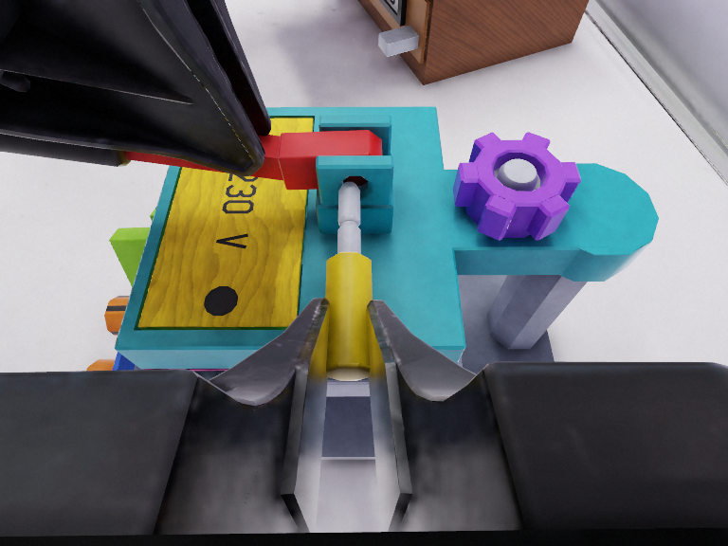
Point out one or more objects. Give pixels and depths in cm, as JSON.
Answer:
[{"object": "star knob", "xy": [482, 201], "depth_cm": 18.2}, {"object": "pin", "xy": [351, 306], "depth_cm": 13.7}]

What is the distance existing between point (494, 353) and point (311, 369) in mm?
231

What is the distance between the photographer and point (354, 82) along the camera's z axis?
1.506 ft

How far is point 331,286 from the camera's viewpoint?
0.471 feet

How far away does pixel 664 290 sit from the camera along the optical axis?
33.4 centimetres

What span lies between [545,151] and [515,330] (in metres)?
0.128

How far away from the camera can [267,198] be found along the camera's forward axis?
0.202m

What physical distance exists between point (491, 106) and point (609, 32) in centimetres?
21.5

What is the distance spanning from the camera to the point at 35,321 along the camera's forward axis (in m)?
0.324

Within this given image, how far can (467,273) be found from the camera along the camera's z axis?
20.5 centimetres

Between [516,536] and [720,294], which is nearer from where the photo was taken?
[516,536]

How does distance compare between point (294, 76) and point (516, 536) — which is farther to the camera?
point (294, 76)

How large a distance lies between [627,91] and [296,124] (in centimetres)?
38.7

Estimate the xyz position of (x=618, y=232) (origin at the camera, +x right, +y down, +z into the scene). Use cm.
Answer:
(10.9, -1.7, 19.2)

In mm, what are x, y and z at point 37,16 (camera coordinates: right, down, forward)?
(-82, -64, 113)

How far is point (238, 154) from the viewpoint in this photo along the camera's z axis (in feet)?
0.523

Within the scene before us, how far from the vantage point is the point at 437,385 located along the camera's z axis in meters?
0.074

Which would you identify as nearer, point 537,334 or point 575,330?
point 537,334
